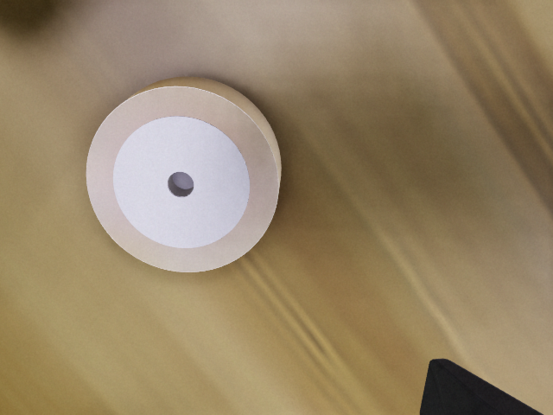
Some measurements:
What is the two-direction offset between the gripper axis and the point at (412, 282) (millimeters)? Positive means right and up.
96, -80
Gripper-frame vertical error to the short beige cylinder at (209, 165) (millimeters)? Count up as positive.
-21
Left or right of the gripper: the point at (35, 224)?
left
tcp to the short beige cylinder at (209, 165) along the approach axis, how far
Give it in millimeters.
149
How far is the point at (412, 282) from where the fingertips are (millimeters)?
196
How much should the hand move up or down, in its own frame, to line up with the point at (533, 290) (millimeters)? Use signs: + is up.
-80
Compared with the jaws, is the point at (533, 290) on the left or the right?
right
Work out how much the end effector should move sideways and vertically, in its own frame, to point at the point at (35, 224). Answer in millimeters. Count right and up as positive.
-74, -63
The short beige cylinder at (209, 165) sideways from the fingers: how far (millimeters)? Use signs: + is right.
6
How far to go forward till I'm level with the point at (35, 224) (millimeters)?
183
